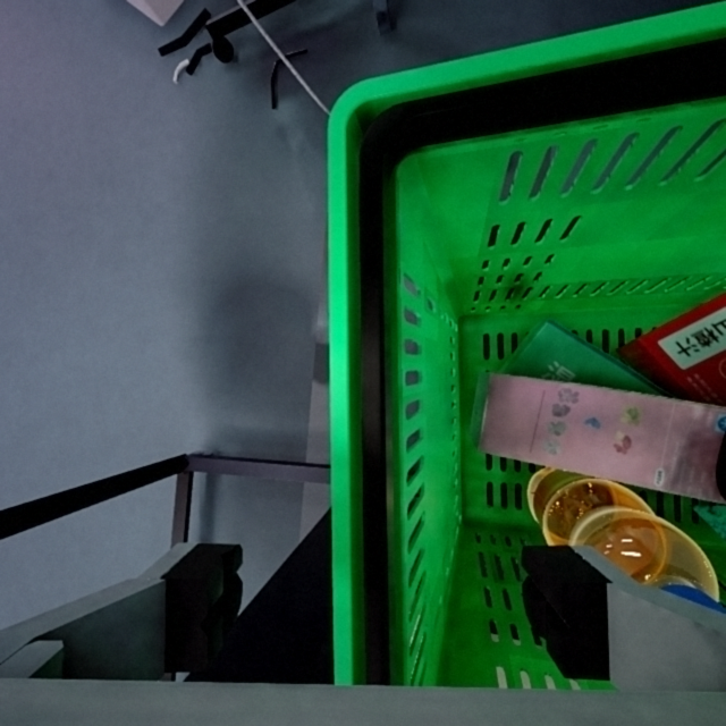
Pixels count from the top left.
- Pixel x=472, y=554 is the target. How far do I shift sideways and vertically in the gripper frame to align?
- right by 77 millimeters, down by 93 millimeters
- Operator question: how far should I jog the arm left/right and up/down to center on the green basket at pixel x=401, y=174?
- right by 9 millimeters, up by 122 millimeters
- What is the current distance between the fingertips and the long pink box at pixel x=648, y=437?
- about 183 millimeters
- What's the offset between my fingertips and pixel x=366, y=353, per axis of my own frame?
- left by 4 millimeters, up by 55 millimeters, forward by 20 millimeters
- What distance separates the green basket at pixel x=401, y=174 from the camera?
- about 123 millimeters
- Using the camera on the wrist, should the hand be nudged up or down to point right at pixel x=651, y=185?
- up
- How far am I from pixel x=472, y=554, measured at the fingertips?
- about 222 millimeters
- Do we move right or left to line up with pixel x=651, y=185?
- right
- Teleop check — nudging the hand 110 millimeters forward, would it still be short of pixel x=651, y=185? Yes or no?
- no
